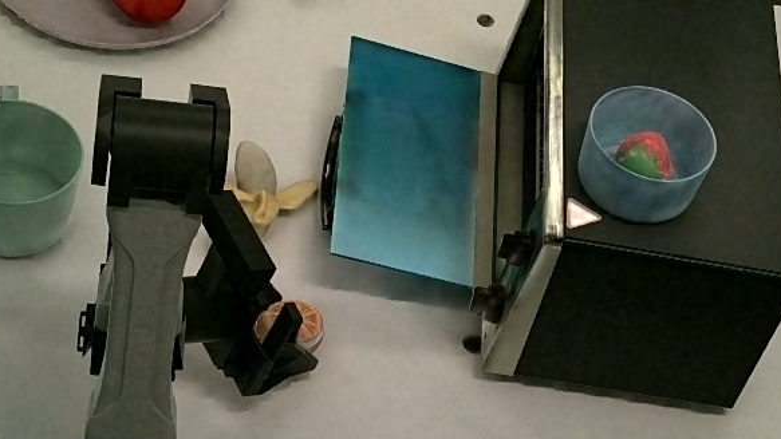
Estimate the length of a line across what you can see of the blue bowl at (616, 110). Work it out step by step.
Physical size ≈ 10.8 cm
Opposite edges: (586, 126), (701, 183)
Apparent size = sqrt((701 - 586)^2 + (183 - 126)^2) = 128 px
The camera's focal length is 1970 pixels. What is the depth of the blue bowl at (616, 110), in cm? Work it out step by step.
Depth = focal length * physical size / apparent size = 1970 * 10.8 / 128 = 166.2 cm
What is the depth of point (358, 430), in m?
1.74
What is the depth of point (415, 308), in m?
1.84
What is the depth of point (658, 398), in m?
1.83
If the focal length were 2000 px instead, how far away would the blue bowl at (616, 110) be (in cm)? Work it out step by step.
Depth = focal length * physical size / apparent size = 2000 * 10.8 / 128 = 168.8 cm
